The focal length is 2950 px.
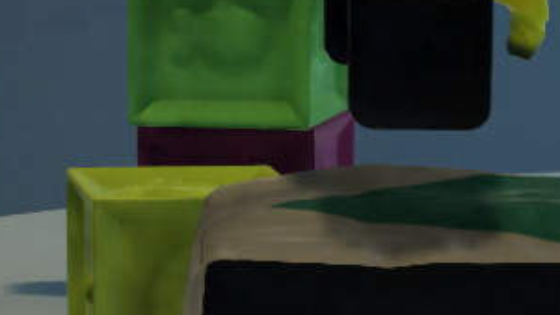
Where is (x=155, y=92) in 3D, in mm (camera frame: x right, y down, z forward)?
(-36, -19, 854)

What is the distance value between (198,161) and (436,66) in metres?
0.410

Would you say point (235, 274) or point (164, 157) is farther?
point (164, 157)

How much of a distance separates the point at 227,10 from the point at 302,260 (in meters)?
0.385

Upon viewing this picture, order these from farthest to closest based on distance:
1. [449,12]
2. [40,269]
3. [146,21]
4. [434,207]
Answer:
1. [40,269]
2. [146,21]
3. [434,207]
4. [449,12]

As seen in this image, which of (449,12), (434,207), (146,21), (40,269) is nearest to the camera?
(449,12)

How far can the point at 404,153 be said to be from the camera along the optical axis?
6.511ft

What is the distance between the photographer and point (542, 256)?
46.6cm

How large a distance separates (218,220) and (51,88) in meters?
1.412

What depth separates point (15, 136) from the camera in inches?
74.69

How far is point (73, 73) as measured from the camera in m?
1.905

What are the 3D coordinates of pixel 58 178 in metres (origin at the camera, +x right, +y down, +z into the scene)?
(-0.143, 0.013, 1.909)

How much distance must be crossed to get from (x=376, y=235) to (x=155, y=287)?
24.3 cm

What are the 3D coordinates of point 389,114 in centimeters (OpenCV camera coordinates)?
(1.7, -0.7, 45.1)

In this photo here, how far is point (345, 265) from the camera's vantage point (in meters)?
0.464

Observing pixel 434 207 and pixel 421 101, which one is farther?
pixel 434 207

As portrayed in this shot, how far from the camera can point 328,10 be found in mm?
541

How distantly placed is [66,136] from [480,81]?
1466 millimetres

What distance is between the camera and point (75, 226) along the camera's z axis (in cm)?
76.0

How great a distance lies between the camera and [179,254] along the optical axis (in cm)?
71.8

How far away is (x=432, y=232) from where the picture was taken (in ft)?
1.578

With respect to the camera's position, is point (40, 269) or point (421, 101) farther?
point (40, 269)
